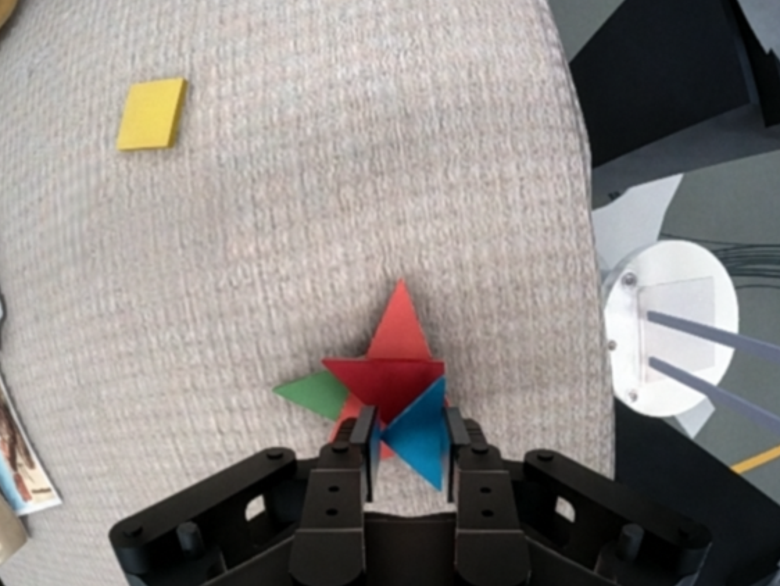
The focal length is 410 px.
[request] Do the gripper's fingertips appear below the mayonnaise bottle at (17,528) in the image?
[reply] No.
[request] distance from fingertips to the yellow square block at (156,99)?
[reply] 20.0 cm, roughly.
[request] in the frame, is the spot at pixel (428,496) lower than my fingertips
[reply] Yes.
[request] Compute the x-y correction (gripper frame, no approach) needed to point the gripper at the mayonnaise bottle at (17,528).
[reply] Shift 33.1 cm left and 12.0 cm down.
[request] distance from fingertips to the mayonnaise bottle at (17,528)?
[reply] 35.3 cm, roughly.
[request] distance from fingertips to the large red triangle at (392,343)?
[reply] 3.9 cm, roughly.
